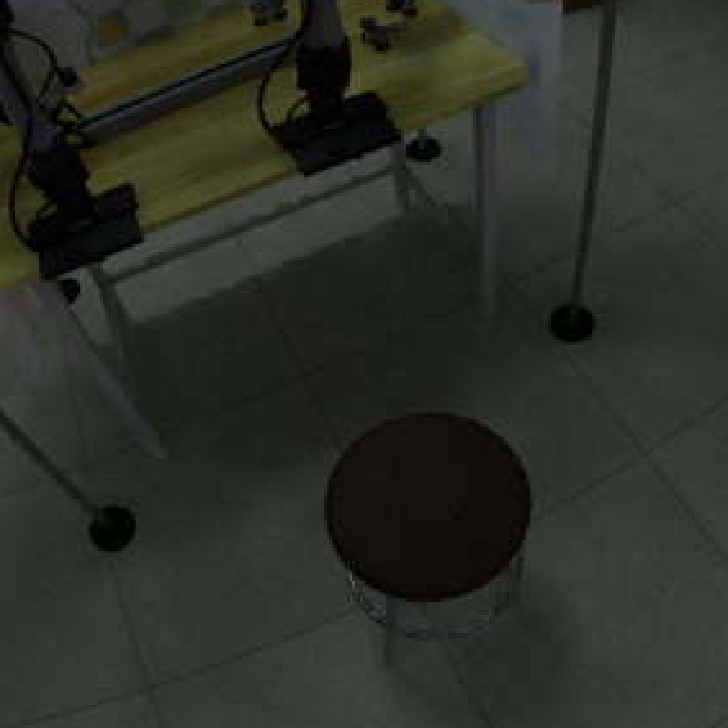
Of the metal rail located at (x=240, y=70) and the spot at (x=160, y=343), the one farther from the camera is the spot at (x=160, y=343).
The direct distance between the stool located at (x=433, y=523) and the spot at (x=364, y=338) works out to 0.85 meters.
Comparing the spot at (x=703, y=389) with the stool located at (x=433, y=523), the object at greater depth is the spot at (x=703, y=389).
The z-distance from the camera to the spot at (x=708, y=549) is 1.41 meters.
Seen from the camera, the spot at (x=641, y=448) lies at a depth of 1.57 meters.
